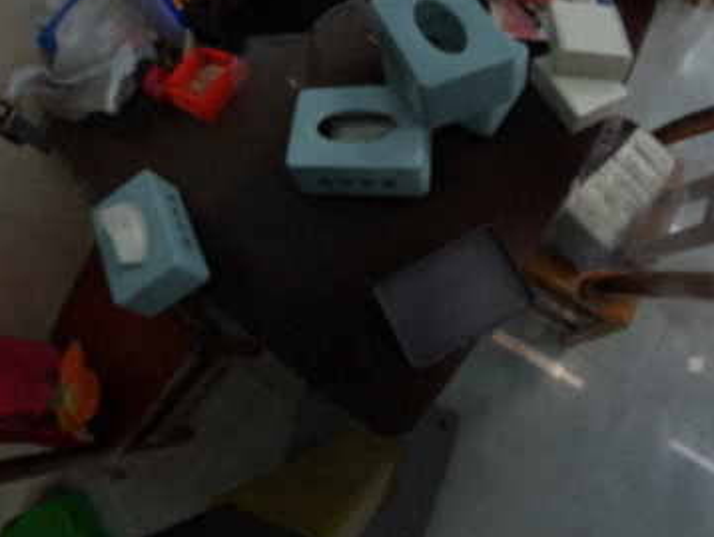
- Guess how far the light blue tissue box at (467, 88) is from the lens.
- 40.5 centimeters
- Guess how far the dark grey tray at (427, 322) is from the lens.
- 48.1 centimeters
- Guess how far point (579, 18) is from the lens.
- 44.4 centimeters
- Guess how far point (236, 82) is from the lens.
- 61.0 centimeters
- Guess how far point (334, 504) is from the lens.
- 58.2 centimeters
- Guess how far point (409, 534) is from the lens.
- 107.0 centimeters
